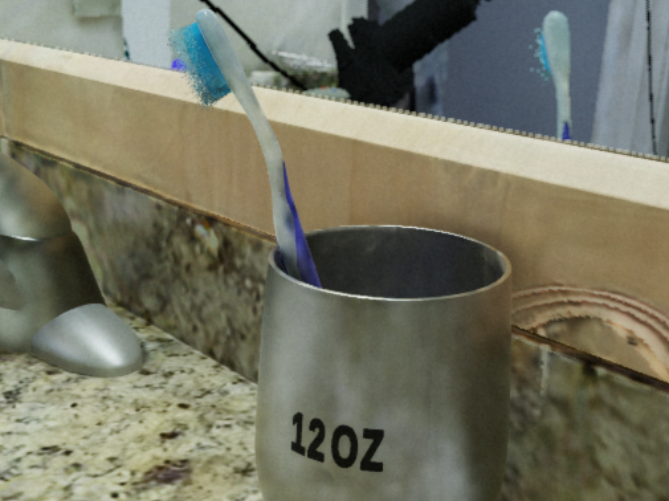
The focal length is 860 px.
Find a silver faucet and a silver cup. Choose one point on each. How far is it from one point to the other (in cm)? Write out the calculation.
Silver faucet: pixel (39, 290), depth ≈ 45.6 cm
Silver cup: pixel (424, 426), depth ≈ 25.5 cm
Difference in the image plane ≈ 19.4 cm
Depth difference = 45.6 - 25.5 = 20.1 cm
Distance = √(difference in the image plane² + depth difference²) = √(19.4² + 20.1²) = 27.9 cm
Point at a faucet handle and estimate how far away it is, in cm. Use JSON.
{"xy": [19, 215], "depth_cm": 44.5}
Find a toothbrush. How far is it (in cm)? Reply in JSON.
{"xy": [203, 40], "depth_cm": 26.6}
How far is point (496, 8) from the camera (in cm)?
30.1
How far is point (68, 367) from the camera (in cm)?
44.5
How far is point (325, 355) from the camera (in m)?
0.252
